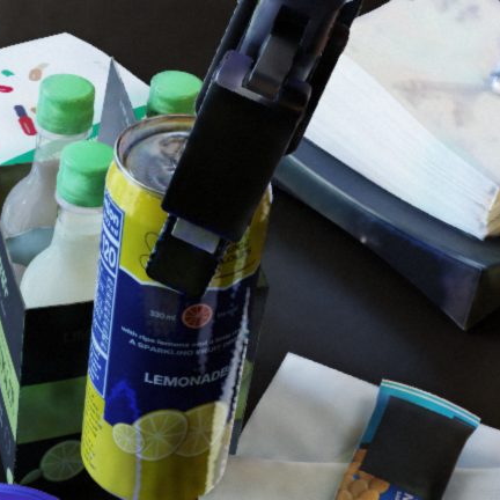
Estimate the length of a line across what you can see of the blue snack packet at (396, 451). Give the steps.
Real size: about 4.6 cm
Opposite edges: (361, 437), (452, 475)
Size in pixels = sqrt((452 - 361)^2 + (475 - 437)^2) = 99 px
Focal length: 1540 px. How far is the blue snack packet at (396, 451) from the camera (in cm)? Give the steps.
Depth = focal length * real size / size in pixels = 1540 * 4.6 / 99 = 71.6 cm
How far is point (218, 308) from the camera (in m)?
0.528
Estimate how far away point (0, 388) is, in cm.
70.6
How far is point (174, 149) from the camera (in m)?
0.532
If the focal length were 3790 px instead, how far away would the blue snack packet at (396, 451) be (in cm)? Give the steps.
Depth = focal length * real size / size in pixels = 3790 * 4.6 / 99 = 176.1 cm
